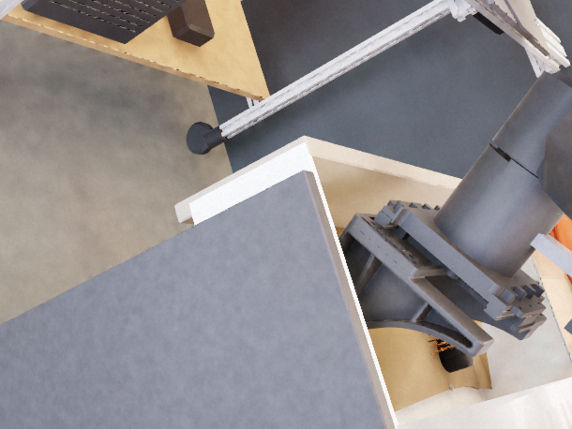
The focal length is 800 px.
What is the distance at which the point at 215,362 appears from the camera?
448 mm

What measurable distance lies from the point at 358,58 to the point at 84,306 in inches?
29.45

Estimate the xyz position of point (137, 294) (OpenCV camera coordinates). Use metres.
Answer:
(-0.090, 0.049, 0.485)

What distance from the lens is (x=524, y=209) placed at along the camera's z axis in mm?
428

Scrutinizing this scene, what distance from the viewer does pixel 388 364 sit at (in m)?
0.59

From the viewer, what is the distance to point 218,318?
0.45m

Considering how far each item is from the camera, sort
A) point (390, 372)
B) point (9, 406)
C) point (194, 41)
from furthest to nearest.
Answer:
1. point (194, 41)
2. point (390, 372)
3. point (9, 406)

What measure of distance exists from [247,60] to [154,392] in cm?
85.3

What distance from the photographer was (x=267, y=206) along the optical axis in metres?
0.44

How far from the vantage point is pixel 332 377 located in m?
0.41

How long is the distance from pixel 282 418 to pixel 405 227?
0.12 metres

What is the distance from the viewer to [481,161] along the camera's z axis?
0.45 m

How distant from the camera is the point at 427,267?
1.437 ft

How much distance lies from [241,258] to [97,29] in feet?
1.94

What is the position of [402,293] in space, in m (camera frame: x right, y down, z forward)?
(0.065, 0.044, 0.447)

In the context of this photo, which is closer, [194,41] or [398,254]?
[398,254]

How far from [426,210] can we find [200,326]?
0.15 m

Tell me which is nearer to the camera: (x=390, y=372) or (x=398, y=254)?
(x=398, y=254)

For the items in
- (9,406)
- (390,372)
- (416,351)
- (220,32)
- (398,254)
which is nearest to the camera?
(398,254)

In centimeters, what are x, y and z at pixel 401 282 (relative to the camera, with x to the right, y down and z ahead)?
(6.5, 3.8, 44.7)

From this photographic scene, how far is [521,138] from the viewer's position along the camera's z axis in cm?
42.7

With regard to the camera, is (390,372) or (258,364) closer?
(258,364)

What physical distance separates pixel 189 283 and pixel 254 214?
0.196ft
